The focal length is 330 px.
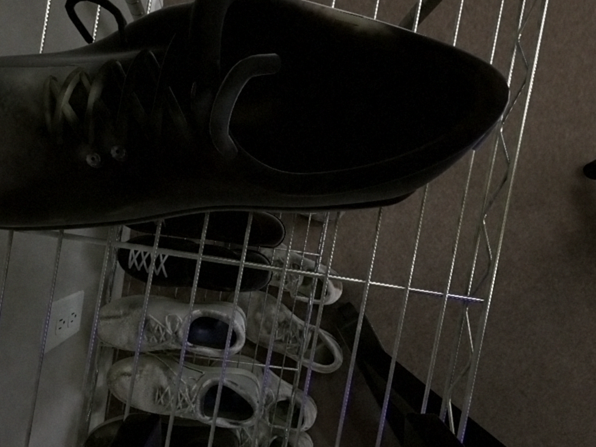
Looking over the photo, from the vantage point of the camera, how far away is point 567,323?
983 millimetres

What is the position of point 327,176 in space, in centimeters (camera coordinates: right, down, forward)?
(1.2, -2.2, 16.3)

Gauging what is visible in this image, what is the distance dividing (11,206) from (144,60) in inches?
3.85

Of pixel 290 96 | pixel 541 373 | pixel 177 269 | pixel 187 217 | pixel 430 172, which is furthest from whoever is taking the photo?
pixel 541 373

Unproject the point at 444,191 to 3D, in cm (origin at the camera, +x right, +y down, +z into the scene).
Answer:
(36.1, -7.7, 91.3)

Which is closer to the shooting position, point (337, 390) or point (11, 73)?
point (11, 73)

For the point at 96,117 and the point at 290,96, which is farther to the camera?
the point at 290,96

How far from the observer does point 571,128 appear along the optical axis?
99.3 centimetres

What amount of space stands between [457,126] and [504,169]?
93.7cm

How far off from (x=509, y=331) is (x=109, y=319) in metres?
0.98

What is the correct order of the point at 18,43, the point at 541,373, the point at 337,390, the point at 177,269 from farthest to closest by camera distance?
the point at 541,373 > the point at 337,390 > the point at 177,269 > the point at 18,43

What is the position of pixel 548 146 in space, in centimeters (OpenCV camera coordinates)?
(64.0, -19.6, 97.8)

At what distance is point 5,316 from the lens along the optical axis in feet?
1.11

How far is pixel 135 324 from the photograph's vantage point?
0.54 metres

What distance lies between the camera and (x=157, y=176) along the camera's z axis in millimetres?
139

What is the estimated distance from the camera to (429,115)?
20.1 cm

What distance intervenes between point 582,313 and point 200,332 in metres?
1.02

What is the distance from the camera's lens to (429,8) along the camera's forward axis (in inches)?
16.96

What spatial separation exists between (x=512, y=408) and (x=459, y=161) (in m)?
0.67

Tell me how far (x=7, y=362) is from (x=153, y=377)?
244 mm

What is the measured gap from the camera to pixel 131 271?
54.2 cm

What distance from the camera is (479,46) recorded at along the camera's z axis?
0.94m

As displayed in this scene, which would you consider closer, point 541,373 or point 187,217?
point 187,217
